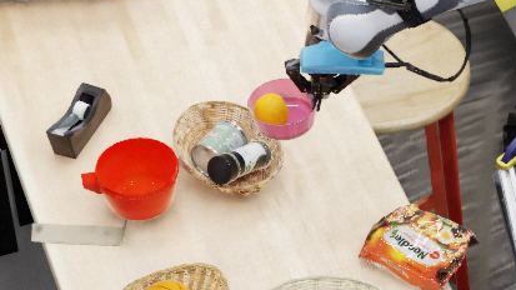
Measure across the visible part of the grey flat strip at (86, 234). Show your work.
Physical size ~ 15.7 cm
Opposite edges: (31, 237), (125, 232)
Size in the image = sqrt((125 - 31)**2 + (237 - 232)**2) = 94 px
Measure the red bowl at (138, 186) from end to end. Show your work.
Physical size ~ 14.2 cm
Opposite edges: (110, 208), (163, 143)
Size in the image = sqrt((163 - 110)**2 + (208 - 143)**2) = 84 px
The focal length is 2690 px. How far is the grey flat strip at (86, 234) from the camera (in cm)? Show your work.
Distance = focal length * physical size / size in the image = 2690 * 15.7 / 94 = 449.3 cm
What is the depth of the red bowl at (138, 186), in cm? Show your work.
Distance = focal length * physical size / size in the image = 2690 * 14.2 / 84 = 454.7 cm
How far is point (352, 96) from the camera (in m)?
4.714
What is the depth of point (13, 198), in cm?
588.3
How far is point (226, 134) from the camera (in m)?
4.539
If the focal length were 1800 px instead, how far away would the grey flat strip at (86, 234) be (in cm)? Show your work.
Distance = focal length * physical size / size in the image = 1800 * 15.7 / 94 = 300.6 cm
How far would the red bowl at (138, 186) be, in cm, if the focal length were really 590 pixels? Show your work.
Distance = focal length * physical size / size in the image = 590 * 14.2 / 84 = 99.7 cm
